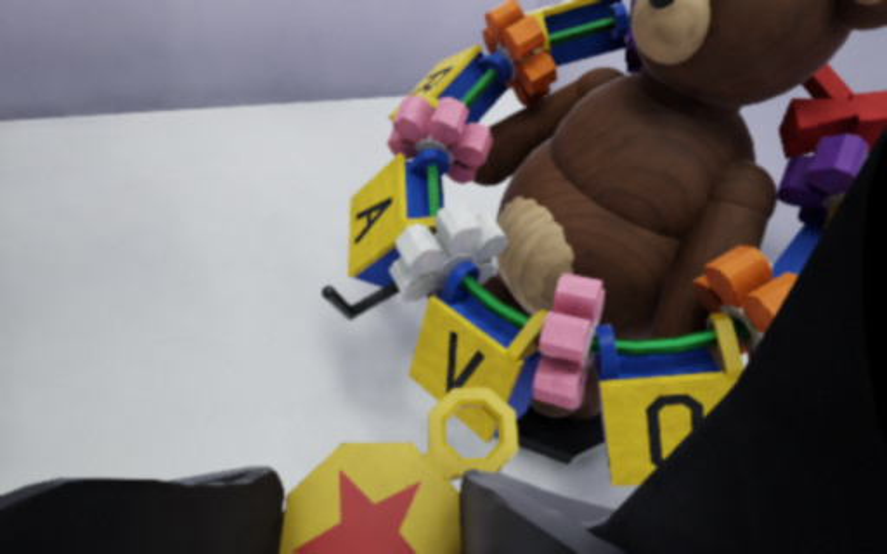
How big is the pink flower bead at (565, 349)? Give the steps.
True size ≈ 4.1 cm
Opposite edges: (555, 404), (580, 277)
Apparent size = sqrt((580 - 555)^2 + (404 - 277)^2) = 129 px
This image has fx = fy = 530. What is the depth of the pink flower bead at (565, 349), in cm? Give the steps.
Distance from the camera = focal length * true size / apparent size = 530 * 4.1 / 129 = 16.8 cm
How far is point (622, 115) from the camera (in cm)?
19.9
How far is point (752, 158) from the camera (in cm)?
20.5
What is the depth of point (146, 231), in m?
0.319
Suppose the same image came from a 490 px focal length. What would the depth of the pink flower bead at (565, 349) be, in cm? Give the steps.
Distance from the camera = focal length * true size / apparent size = 490 * 4.1 / 129 = 15.6 cm
